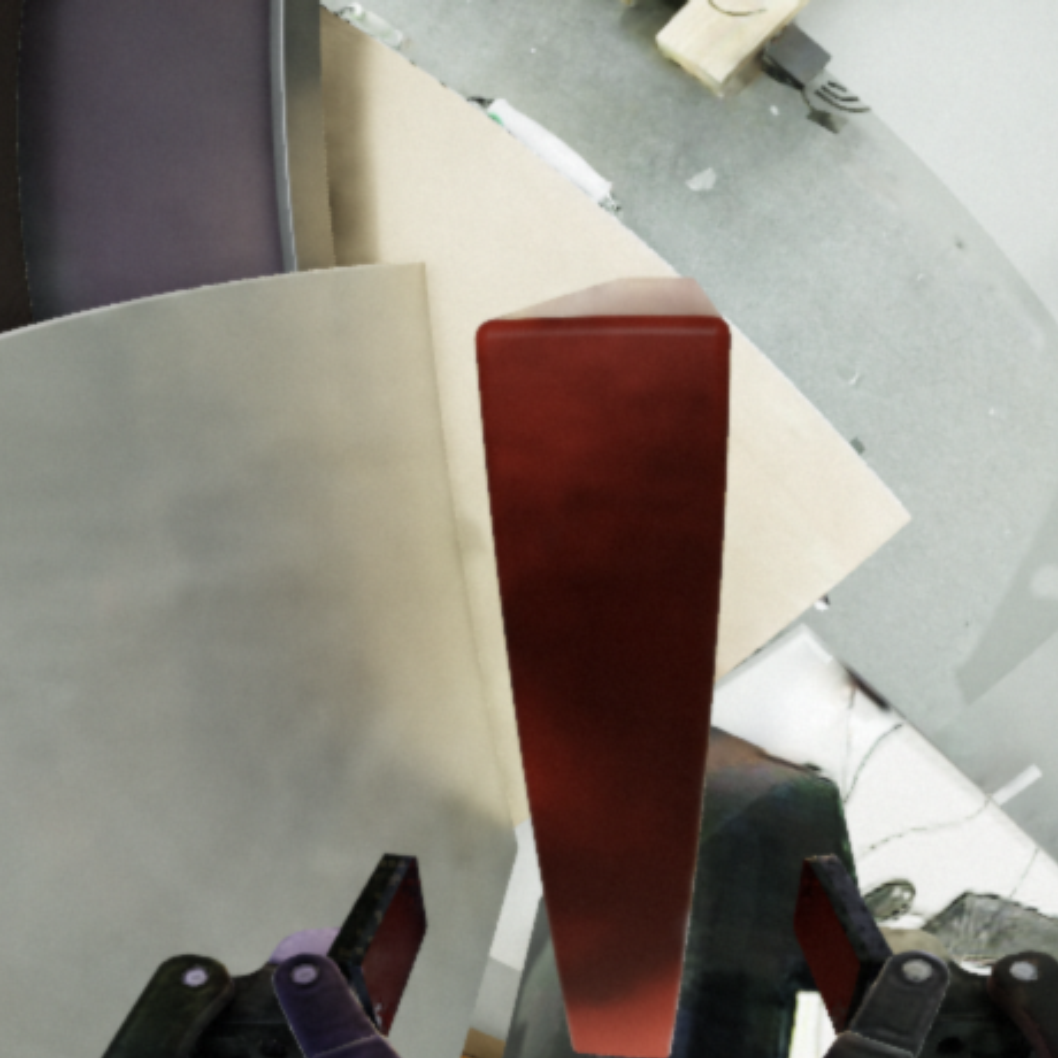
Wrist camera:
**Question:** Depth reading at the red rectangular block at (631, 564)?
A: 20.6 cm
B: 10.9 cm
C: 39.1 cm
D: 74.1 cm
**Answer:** B

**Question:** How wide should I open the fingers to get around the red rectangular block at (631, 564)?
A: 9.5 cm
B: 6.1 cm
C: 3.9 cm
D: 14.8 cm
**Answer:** C

